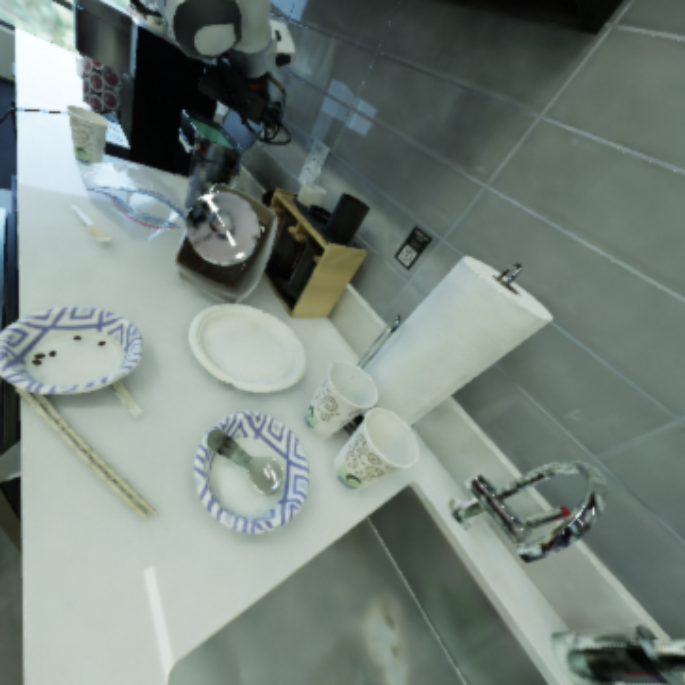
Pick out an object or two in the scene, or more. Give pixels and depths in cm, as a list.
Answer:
- paper towel roll (485, 316): 38.1 cm
- bowl (261, 434): 40.8 cm
- paper cup (85, 127): 61.3 cm
- white plate (248, 357): 51.3 cm
- plastic zip bag (117, 185): 55.1 cm

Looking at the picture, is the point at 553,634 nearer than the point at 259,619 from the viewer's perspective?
No

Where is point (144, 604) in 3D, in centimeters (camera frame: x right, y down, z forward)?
(-18.8, 24.0, 24.0)

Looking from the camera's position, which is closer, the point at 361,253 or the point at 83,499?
the point at 83,499

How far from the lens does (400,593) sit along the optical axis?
55.3 cm

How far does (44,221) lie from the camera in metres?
0.466

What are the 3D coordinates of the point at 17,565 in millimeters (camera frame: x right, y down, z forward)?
(-919, 616, 670)

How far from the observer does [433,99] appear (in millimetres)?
571

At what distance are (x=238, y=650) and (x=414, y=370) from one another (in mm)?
451

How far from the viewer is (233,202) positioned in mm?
487

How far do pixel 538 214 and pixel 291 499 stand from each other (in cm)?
55.1

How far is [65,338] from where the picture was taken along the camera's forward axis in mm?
347

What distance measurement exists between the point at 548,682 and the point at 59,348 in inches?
31.53

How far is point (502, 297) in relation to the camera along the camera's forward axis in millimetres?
366

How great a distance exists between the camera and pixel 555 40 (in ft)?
1.504

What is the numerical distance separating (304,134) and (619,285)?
0.789m

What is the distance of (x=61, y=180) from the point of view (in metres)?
0.574

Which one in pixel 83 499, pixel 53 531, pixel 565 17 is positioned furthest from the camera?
pixel 565 17
